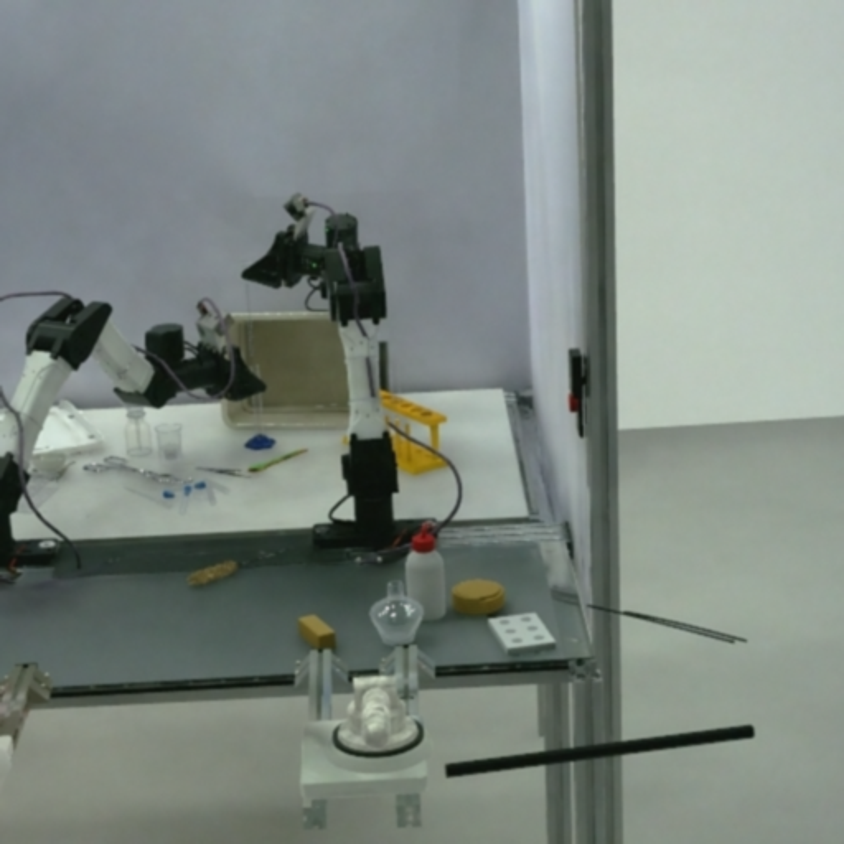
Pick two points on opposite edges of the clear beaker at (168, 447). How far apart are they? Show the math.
Actual size ≈ 7.4 cm
Edge pixels: (167, 423), (170, 462)
Size in pixels = √((170 - 167)² + (462 - 423)²) = 39 px
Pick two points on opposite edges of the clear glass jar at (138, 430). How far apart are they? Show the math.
Actual size ≈ 7.5 cm
Edge pixels: (138, 415), (138, 456)
Size in pixels = 456 - 415 = 41 px
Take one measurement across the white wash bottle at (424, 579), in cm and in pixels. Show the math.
Actual size ≈ 13.1 cm
Edge pixels: (421, 532), (428, 621)
Size in pixels = √((428 - 421)² + (621 - 532)²) = 89 px
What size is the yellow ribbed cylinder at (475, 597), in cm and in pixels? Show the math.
Actual size ≈ 7.7 cm
Edge pixels: (451, 597), (504, 597)
Size in pixels = 504 - 451 = 53 px
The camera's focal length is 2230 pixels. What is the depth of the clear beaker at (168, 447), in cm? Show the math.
Depth = focal length · actual size / size in pixels = 2230 · 7.4 / 39 = 423.1 cm
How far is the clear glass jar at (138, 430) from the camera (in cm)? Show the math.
Depth = focal length · actual size / size in pixels = 2230 · 7.5 / 41 = 407.9 cm
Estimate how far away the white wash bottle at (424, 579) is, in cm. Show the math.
Depth = focal length · actual size / size in pixels = 2230 · 13.1 / 89 = 328.2 cm
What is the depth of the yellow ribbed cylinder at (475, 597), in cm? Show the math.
Depth = focal length · actual size / size in pixels = 2230 · 7.7 / 53 = 324.0 cm
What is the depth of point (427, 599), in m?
3.254
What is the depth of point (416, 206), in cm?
422.0
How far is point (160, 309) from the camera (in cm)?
427.1
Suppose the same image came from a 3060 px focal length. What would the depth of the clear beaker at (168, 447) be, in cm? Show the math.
Depth = focal length · actual size / size in pixels = 3060 · 7.4 / 39 = 580.6 cm
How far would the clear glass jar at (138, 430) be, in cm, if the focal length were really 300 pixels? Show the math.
Depth = focal length · actual size / size in pixels = 300 · 7.5 / 41 = 54.9 cm
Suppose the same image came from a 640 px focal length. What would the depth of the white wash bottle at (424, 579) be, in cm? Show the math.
Depth = focal length · actual size / size in pixels = 640 · 13.1 / 89 = 94.2 cm
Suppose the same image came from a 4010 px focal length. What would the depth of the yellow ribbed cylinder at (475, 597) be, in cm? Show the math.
Depth = focal length · actual size / size in pixels = 4010 · 7.7 / 53 = 582.6 cm
